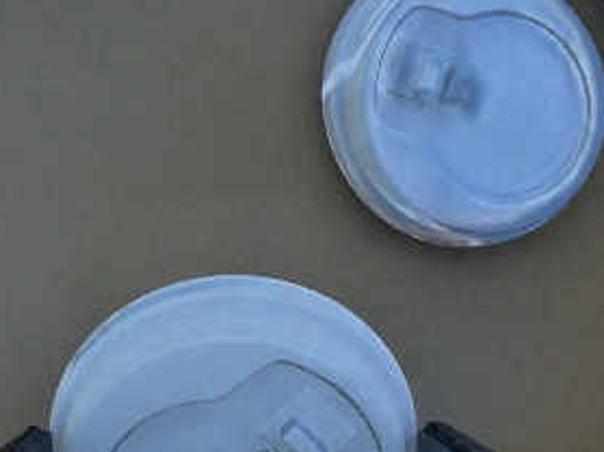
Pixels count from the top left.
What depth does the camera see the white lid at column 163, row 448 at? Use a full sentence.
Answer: Measured from the camera, the white lid at column 163, row 448 is 13.0cm away.
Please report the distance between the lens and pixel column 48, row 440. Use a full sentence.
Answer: Along the camera's viewing axis, pixel column 48, row 440 is 13.2cm out.
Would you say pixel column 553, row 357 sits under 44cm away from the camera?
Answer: Yes
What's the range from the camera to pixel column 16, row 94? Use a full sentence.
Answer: From the lens, pixel column 16, row 94 is about 17.7cm away.
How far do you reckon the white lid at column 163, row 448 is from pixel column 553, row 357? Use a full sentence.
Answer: The Euclidean distance from the white lid at column 163, row 448 to pixel column 553, row 357 measures 13.1cm.
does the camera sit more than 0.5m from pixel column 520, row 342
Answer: No
